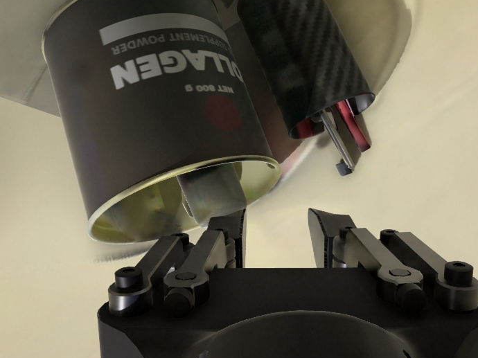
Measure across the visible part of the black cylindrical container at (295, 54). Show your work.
Real size ≈ 6.3 cm
Endpoints: (262, 69), (343, 35)
Apparent size = √((343 − 262)² + (69 − 35)²) = 88 px
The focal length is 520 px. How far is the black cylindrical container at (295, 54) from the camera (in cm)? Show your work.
Depth = focal length × real size ÷ apparent size = 520 × 6.3 ÷ 88 = 37.2 cm
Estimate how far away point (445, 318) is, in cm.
11.7
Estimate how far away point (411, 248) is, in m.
0.142
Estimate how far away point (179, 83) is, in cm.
30.7
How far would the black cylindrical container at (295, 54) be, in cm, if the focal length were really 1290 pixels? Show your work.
Depth = focal length × real size ÷ apparent size = 1290 × 6.3 ÷ 88 = 92.4 cm
